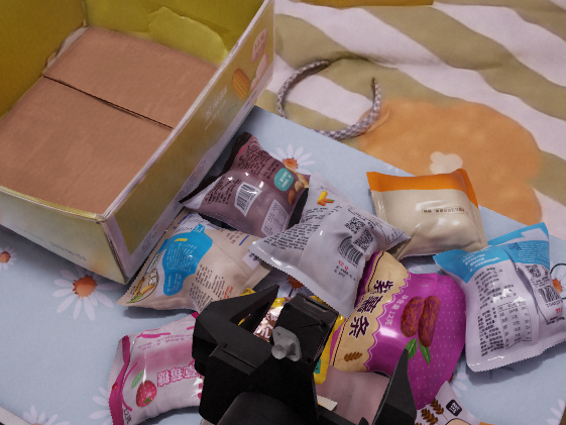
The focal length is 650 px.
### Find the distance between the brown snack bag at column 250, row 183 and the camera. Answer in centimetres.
approx. 62.8 cm

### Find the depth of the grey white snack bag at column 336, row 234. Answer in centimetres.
approx. 57.3 cm

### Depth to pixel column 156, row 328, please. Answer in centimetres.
approx. 59.9 cm

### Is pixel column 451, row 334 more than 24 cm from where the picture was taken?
yes

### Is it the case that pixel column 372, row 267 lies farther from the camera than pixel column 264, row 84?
no

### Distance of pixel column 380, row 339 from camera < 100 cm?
yes

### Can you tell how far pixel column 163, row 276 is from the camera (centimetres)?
approx. 59.0 cm

